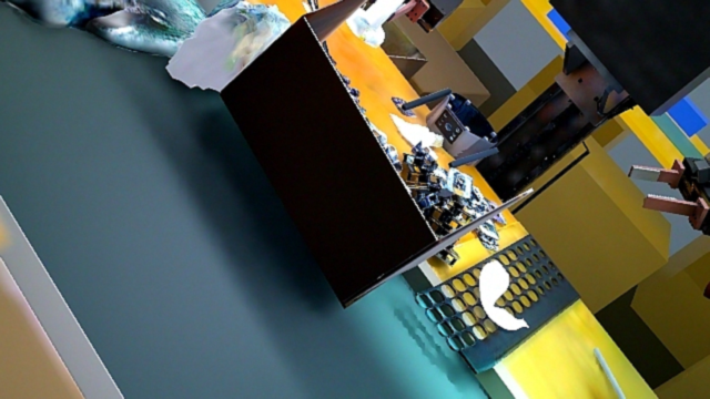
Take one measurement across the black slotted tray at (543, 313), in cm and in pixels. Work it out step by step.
Real size ≈ 12.7 cm
Opposite edges: (471, 266), (528, 339)
Size in the image = sqrt((528 - 471)^2 + (339 - 266)^2) = 93 px
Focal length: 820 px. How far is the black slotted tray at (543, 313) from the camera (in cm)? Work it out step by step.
Distance = focal length * real size / size in the image = 820 * 12.7 / 93 = 112.0 cm
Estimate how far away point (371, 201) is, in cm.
84.9
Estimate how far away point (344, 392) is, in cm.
81.2
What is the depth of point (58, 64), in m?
0.833
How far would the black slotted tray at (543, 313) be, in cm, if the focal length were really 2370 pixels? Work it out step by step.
Distance = focal length * real size / size in the image = 2370 * 12.7 / 93 = 323.6 cm
